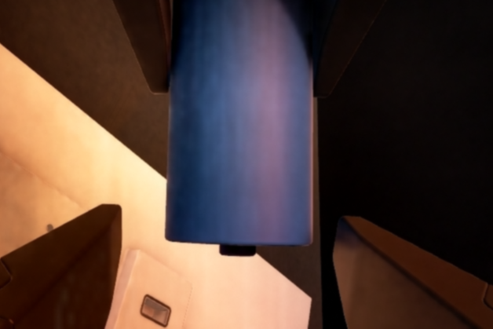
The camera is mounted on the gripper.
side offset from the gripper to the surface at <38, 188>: left by 0.078m
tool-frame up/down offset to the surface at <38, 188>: down by 0.042m
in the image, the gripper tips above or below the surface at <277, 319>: above
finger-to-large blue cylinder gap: 0.032m
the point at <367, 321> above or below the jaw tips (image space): below
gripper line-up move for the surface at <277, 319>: right by 0.050m, down by 0.197m
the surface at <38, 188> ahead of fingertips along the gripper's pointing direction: 0.115m
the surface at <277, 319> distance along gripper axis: 0.228m
